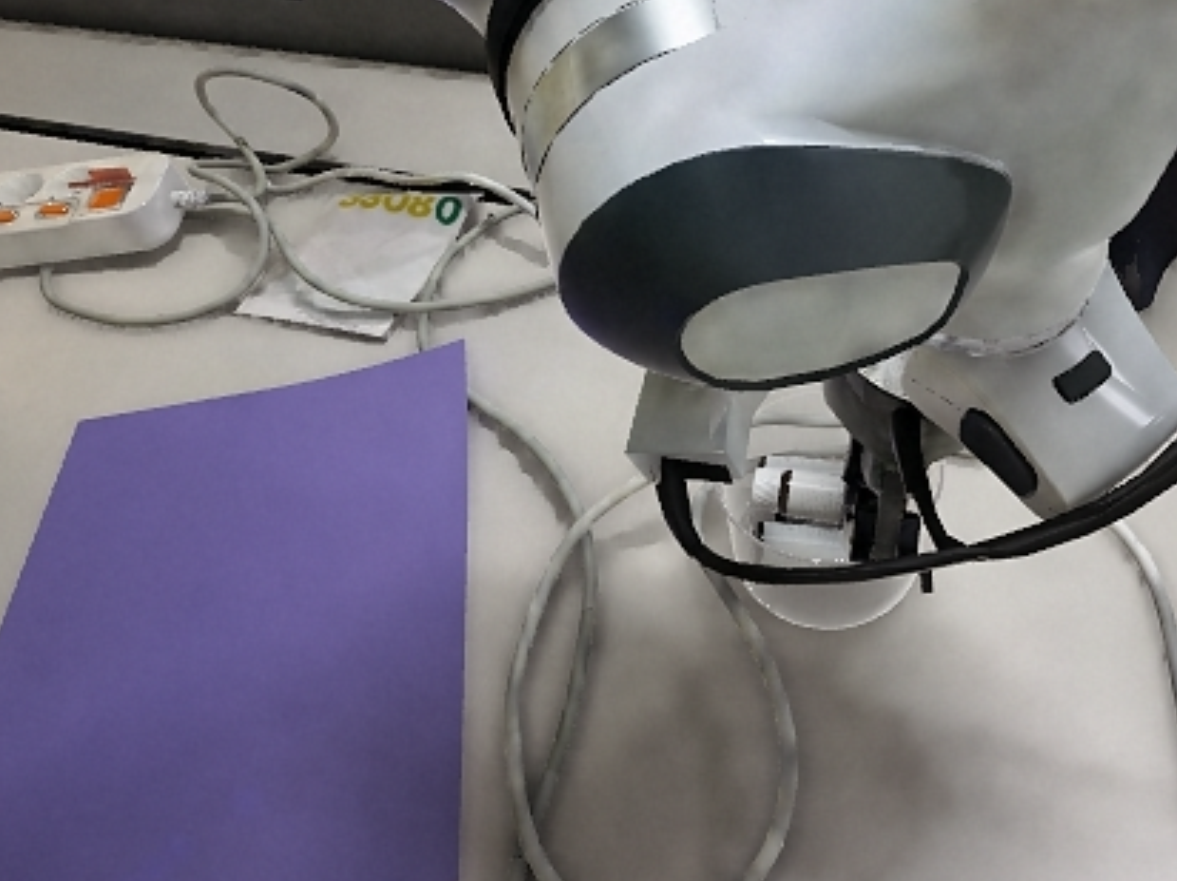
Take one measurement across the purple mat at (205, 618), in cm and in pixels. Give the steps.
Real size ≈ 26.2 cm
Endpoints: (2, 618), (463, 618)
Apparent size = 463 - 2 = 461 px
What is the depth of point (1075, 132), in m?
0.234
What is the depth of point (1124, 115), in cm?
23.3
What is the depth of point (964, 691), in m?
0.502
